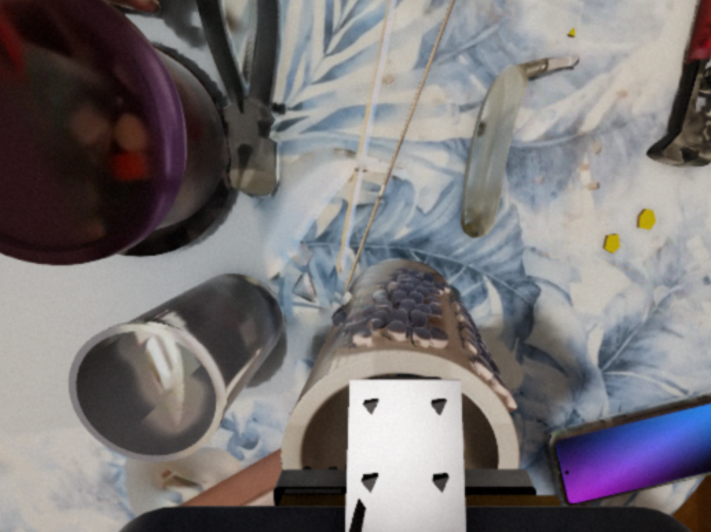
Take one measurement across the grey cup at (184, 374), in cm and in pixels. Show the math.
Actual size ≈ 7.9 cm
Endpoints: (152, 308), (214, 434)
Size in the image = sqrt((214 - 152)^2 + (434 - 308)^2) = 140 px
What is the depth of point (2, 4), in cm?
17.1
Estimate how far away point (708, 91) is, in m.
0.24
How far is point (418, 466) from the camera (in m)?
0.08
